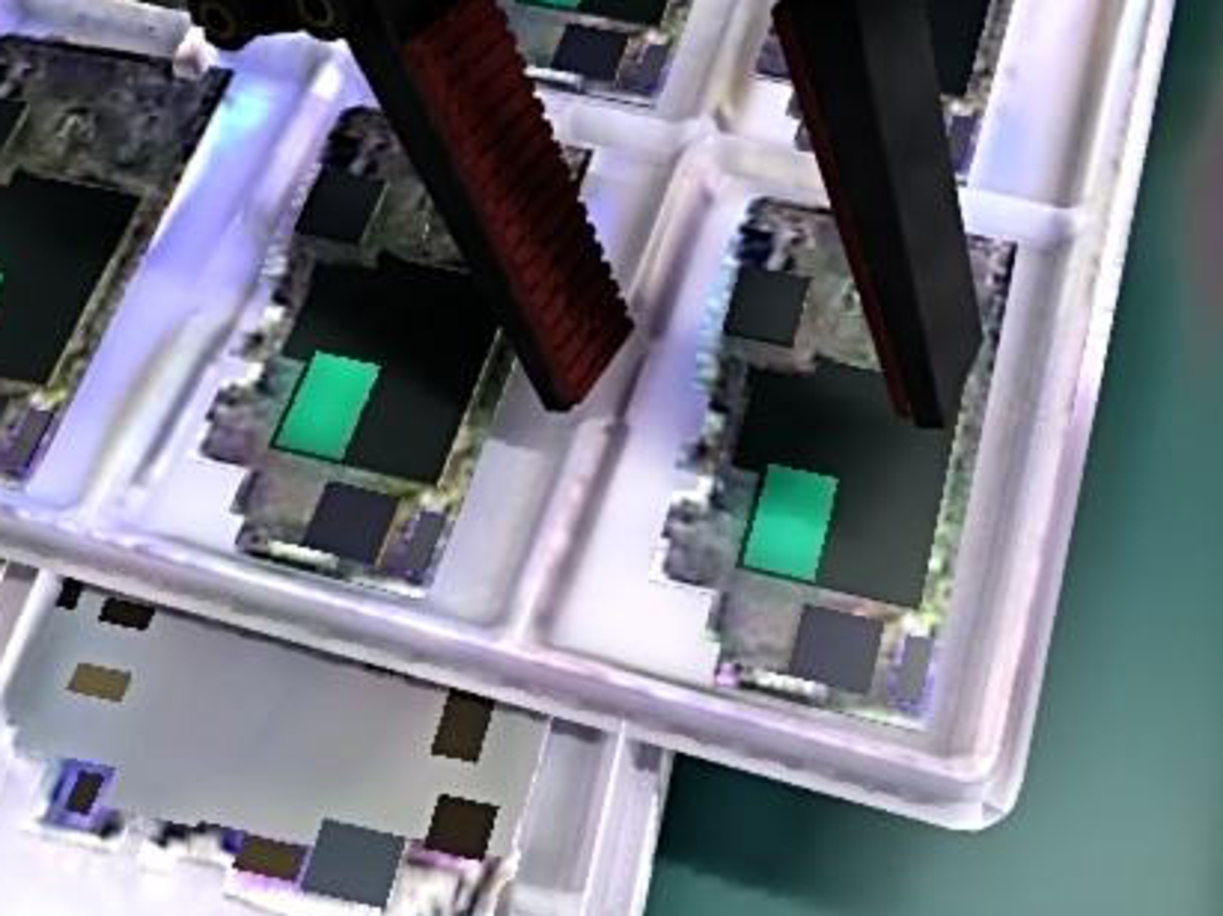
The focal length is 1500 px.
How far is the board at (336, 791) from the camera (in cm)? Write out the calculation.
Actual span: about 9.2 cm
Edge pixels: (15, 700), (517, 843)
Apparent span = sqrt((517 - 15)^2 + (843 - 700)^2) = 522 px
Distance from the camera = focal length * actual span / apparent span = 1500 * 9.2 / 522 = 26.4 cm
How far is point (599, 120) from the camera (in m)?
0.30
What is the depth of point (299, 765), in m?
0.26
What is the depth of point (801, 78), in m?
0.20
